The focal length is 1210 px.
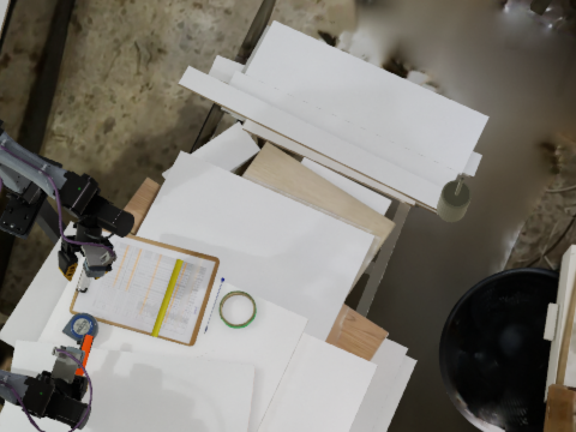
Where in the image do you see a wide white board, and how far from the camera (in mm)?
(366,96), 3364 mm

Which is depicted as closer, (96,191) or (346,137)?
(96,191)

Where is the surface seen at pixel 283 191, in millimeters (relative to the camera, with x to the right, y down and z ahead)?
(-11, -65, 3210)

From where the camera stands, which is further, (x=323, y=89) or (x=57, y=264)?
(x=323, y=89)

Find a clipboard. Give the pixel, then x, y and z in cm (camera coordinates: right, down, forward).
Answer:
(135,263), at (-37.4, 11.6, 296.0)

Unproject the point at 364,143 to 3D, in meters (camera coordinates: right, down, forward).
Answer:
(0.209, -0.199, 3.329)

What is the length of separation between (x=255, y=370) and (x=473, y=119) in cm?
98.3

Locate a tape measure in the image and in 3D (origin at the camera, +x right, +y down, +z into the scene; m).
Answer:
(76, 325), at (-0.504, 0.261, 2.879)

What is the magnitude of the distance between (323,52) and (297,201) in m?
0.471

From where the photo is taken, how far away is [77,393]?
2.721m

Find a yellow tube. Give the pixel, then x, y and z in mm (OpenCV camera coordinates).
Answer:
(157, 327), at (-312, 266, 2905)

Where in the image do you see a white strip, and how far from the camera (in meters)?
[381, 148], 3.324 meters

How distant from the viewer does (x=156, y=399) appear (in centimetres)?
284.3

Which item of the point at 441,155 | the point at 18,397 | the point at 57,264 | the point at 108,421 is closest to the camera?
the point at 18,397

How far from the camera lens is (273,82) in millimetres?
3383

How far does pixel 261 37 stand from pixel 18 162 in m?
1.071

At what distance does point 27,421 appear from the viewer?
111.62 inches

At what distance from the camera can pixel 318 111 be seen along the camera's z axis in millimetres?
3357

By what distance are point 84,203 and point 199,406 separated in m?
0.576

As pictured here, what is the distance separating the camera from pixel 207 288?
2.936 metres

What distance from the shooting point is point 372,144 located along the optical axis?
332.7cm

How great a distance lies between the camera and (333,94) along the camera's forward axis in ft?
11.052
